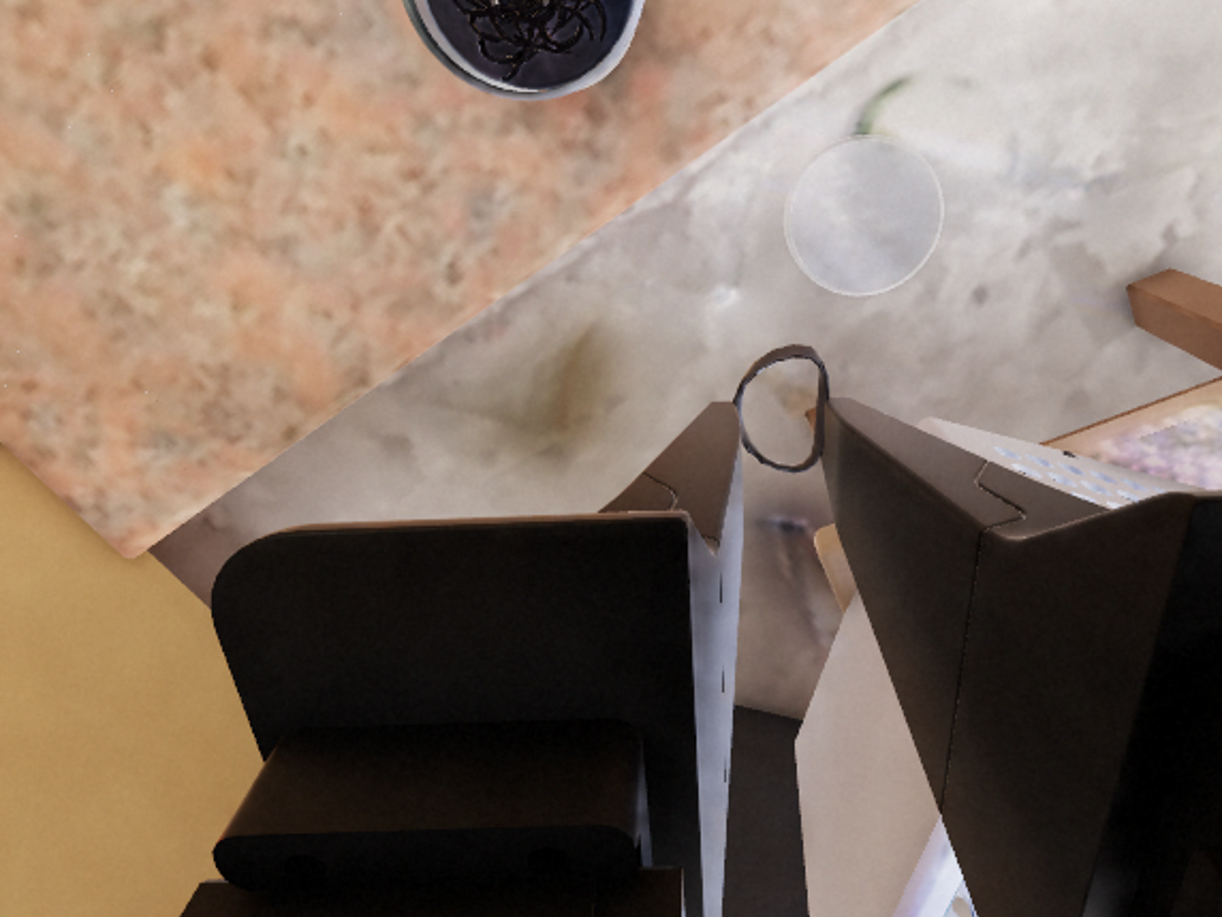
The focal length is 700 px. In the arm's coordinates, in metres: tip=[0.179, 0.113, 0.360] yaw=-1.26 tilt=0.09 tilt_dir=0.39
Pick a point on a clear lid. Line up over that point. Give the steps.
Clear lid: pixel (874, 238)
Going straight down, the gripper lands at: (715, 239)
Gap right in the picture ≈ 0.083 m
Gap up in the picture ≈ -0.003 m
Picture right, in the arm's axes = (cos(yaw), sin(yaw)) = (cos(-1.26), sin(-1.26)) = (0.306, -0.952)
Picture up, in the arm's axes = (-sin(yaw), cos(yaw)) = (0.952, 0.306)
Move = gap right * picture right + gap up * picture up = 0.083 * (0.306, -0.952) + (-0.003) * (0.952, 0.306) = (0.023, -0.080) m
Target = tip + move = (0.179, 0.113) + (0.023, -0.080) = (0.202, 0.033) m
Length of the move = sqrt(0.023^2 + (-0.080)^2) = 0.083 m
Lined up to begin with (within 0.02 m)? 0.083 >= 0.02, so no
